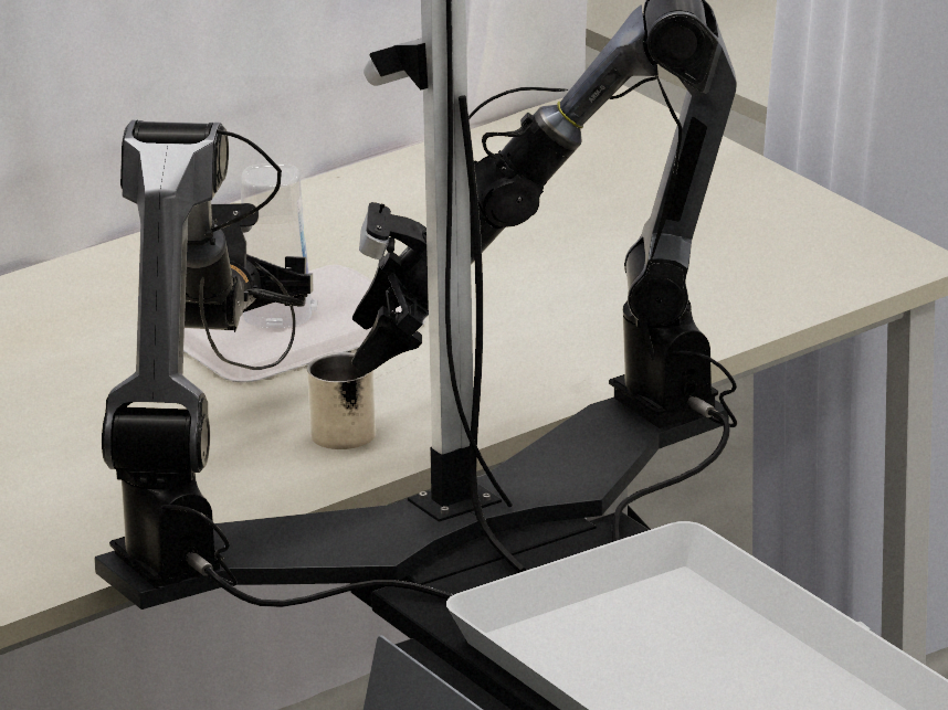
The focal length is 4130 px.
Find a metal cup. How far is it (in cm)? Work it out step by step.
Position in the image: (335, 395)
Edges: (339, 352), (344, 449)
Span in pixels = sqrt((344 - 339)^2 + (449 - 352)^2) = 97 px
Real span: about 10.5 cm
Depth = focal length * real span / span in pixels = 4130 * 10.5 / 97 = 447.1 cm
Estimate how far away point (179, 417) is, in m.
3.98
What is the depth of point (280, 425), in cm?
439.3
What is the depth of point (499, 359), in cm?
452.3
